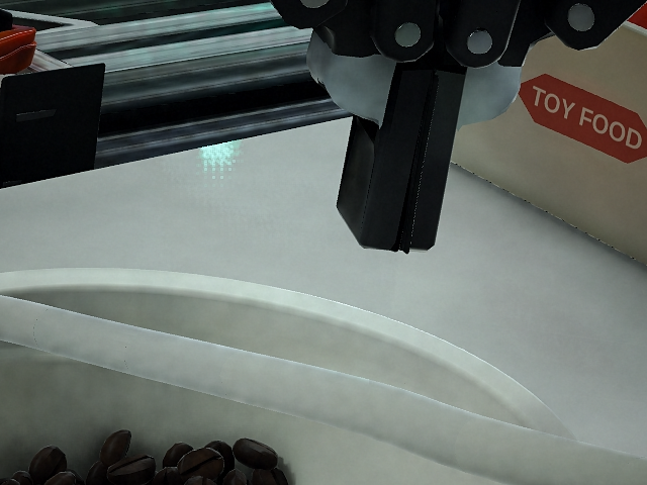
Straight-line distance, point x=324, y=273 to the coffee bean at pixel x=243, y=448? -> Approximately 18.0cm
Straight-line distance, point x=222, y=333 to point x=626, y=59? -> Approximately 24.2cm
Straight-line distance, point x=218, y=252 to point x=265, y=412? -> Approximately 17.8cm
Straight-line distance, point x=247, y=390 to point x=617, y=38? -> Approximately 42.3cm
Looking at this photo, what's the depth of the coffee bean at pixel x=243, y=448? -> Approximately 65.2cm
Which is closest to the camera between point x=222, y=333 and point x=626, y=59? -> Point x=222, y=333
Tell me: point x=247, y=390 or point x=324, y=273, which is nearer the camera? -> Point x=247, y=390
